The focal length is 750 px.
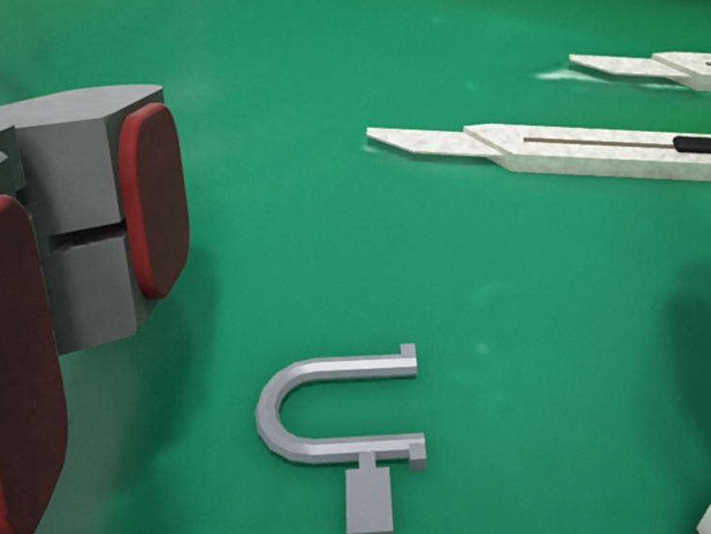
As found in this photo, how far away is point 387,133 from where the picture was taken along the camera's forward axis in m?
0.215

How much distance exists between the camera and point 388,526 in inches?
5.30

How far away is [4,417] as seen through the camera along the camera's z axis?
7.0 cm

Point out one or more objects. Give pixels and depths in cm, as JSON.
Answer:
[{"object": "utility knife", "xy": [653, 159], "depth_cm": 20.1}, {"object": "grey hook", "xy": [369, 486], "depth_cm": 14.0}]

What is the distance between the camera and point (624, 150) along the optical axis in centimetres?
20.4

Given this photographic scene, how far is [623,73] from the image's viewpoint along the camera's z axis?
23.7 cm

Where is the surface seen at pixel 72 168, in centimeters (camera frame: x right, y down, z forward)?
(-4.0, -1.4, 11.0)

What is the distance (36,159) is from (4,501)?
0.175ft

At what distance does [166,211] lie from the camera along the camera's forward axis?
0.432ft

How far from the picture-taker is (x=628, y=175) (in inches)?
8.08

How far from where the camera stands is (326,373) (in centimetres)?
15.8

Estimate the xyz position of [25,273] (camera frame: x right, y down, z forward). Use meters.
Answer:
(-0.032, 0.000, 0.078)
